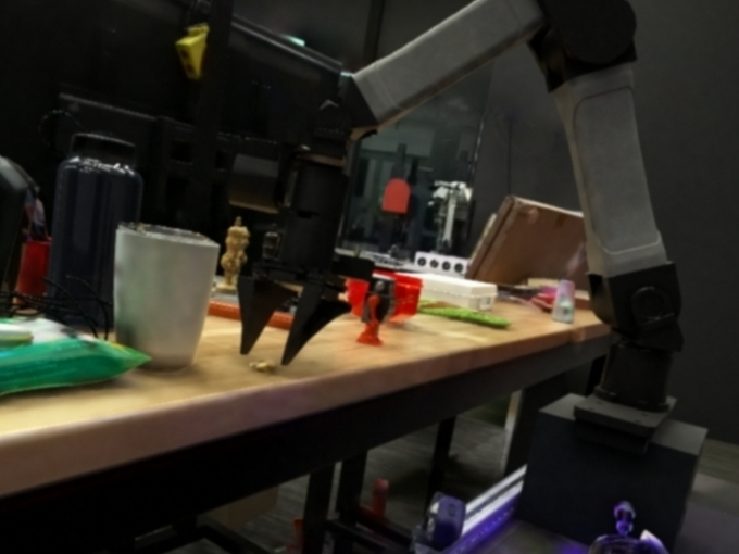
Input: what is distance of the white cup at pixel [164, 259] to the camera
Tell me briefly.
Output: The camera is 542 mm from the white cup at pixel [164, 259].
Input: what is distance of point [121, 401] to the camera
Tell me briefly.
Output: The camera is 463 mm from point [121, 401].
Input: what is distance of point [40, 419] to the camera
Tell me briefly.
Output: The camera is 394 mm from point [40, 419].
